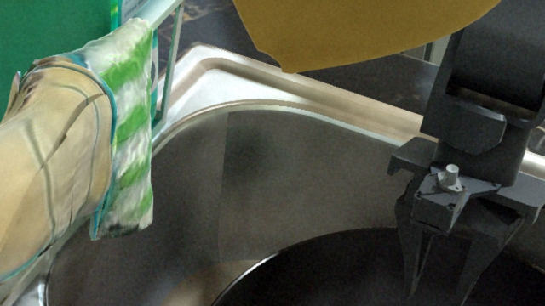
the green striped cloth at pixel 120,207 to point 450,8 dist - 43.3 cm
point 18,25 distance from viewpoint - 88.4 cm
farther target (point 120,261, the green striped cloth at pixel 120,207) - point 120,261
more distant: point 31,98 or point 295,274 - point 295,274
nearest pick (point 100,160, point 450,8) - point 450,8
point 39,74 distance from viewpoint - 79.0 cm
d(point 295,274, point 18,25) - 29.4 cm
